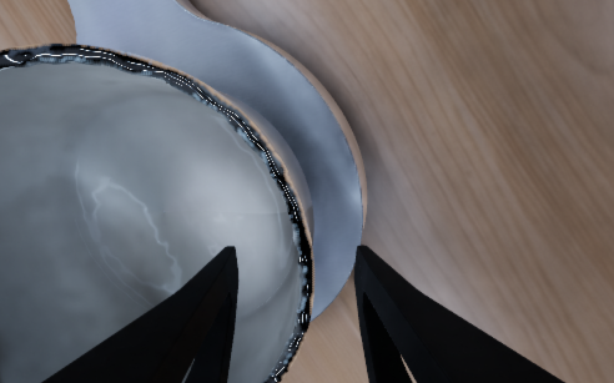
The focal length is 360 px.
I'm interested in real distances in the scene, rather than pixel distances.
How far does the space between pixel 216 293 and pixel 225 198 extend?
74 millimetres

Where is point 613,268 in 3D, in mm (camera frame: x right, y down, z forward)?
(132, 34, 162)

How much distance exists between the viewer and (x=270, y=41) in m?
0.161

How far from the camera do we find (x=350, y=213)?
6.31 inches

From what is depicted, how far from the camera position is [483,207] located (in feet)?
0.540

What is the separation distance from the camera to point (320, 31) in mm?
156

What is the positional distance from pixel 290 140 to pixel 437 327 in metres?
0.106

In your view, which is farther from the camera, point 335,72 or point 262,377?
point 335,72

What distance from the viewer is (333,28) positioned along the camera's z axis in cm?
15.5

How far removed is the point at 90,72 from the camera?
0.103m

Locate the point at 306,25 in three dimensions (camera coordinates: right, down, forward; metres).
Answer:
(-0.001, -0.072, 0.156)

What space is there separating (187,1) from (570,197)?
186 mm

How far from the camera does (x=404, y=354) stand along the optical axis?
70 mm

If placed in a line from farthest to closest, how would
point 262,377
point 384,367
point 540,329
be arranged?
1. point 540,329
2. point 262,377
3. point 384,367

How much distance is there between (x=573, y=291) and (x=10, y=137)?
0.238 metres

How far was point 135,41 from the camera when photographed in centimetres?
15.6

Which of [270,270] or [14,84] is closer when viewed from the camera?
[14,84]

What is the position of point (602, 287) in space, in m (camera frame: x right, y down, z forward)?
(0.130, 0.043, 0.165)

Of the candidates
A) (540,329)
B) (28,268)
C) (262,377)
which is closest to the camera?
(262,377)

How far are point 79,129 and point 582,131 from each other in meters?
0.205

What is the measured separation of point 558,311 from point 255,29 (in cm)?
19.1

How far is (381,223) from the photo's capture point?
176mm

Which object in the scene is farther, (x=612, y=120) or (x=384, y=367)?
(x=612, y=120)
